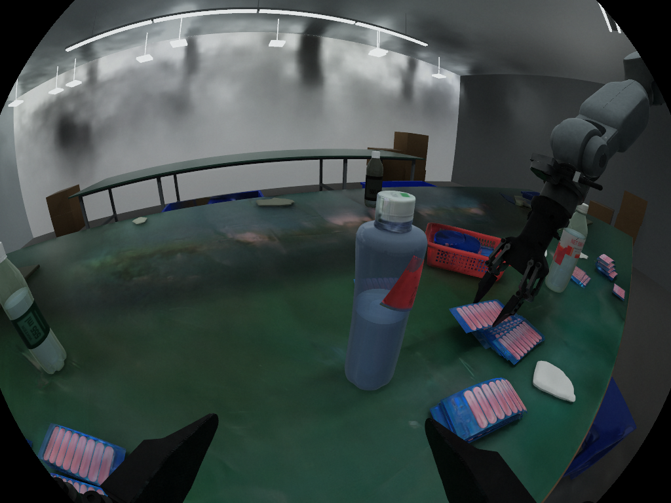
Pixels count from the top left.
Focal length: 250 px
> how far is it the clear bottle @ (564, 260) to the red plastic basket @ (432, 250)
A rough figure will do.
Roughly 34 cm
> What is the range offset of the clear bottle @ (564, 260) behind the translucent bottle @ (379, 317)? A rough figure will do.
Roughly 19 cm
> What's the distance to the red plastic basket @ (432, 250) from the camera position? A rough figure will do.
Roughly 53 cm
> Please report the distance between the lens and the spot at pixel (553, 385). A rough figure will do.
Roughly 23 cm
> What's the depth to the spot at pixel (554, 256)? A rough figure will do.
Roughly 45 cm
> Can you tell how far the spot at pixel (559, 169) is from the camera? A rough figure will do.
Roughly 22 cm
